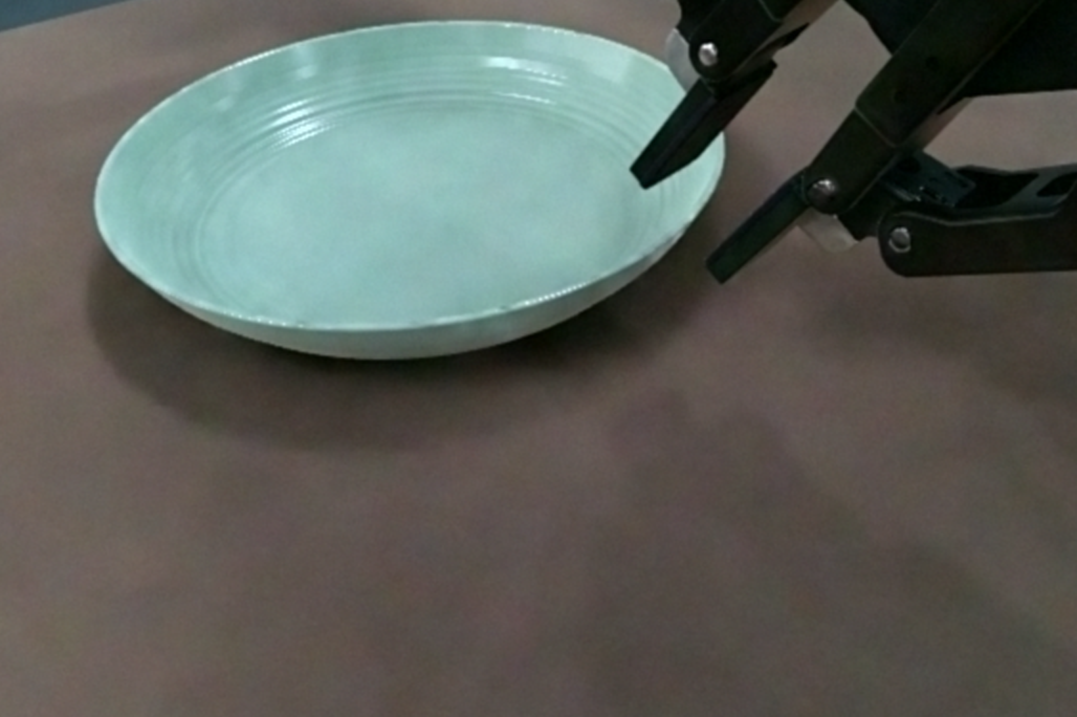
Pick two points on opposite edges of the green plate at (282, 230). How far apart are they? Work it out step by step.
Actual span ~ 19.5 cm
Opposite edges: (97, 225), (724, 156)
Apparent span = sqrt((724 - 97)**2 + (225 - 156)**2) = 631 px
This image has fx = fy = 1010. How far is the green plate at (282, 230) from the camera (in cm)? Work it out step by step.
Distance from the camera = focal length * actual span / apparent span = 1010 * 19.5 / 631 = 31.2 cm
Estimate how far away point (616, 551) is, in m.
0.229
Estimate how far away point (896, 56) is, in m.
0.174
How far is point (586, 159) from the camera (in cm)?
36.2
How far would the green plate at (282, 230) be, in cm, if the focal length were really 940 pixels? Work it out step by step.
Distance from the camera = focal length * actual span / apparent span = 940 * 19.5 / 631 = 29.0 cm
